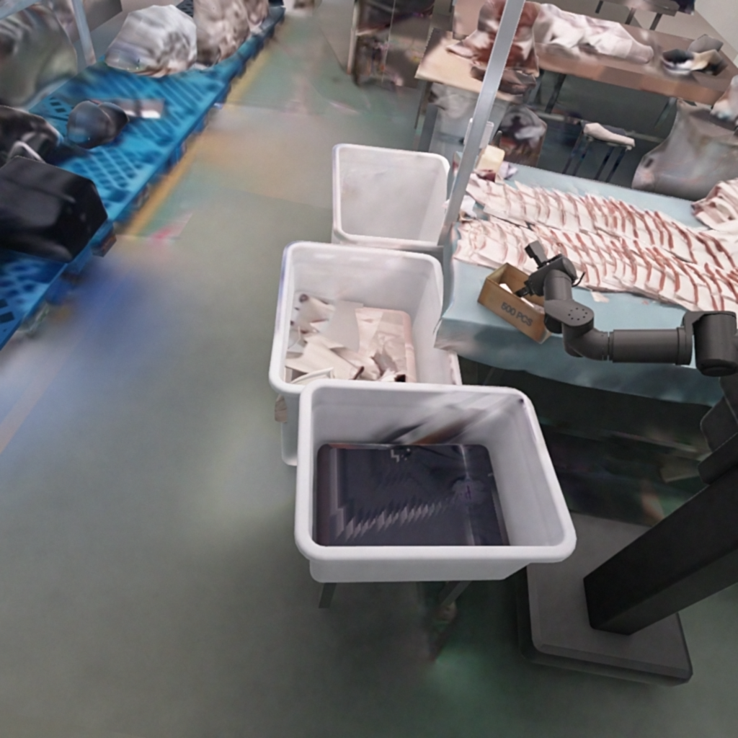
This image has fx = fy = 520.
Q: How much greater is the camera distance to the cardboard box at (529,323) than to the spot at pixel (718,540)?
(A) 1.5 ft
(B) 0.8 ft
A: A
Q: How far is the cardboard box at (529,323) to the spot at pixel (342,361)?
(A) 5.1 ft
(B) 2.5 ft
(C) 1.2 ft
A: B
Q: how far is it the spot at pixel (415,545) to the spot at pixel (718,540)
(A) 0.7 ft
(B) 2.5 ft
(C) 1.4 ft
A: B
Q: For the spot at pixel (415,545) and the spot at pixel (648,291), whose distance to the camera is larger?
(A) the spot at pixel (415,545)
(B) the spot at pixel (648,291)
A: B
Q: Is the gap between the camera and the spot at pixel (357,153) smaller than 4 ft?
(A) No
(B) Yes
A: A
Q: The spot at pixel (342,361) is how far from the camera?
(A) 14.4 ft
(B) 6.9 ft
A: B
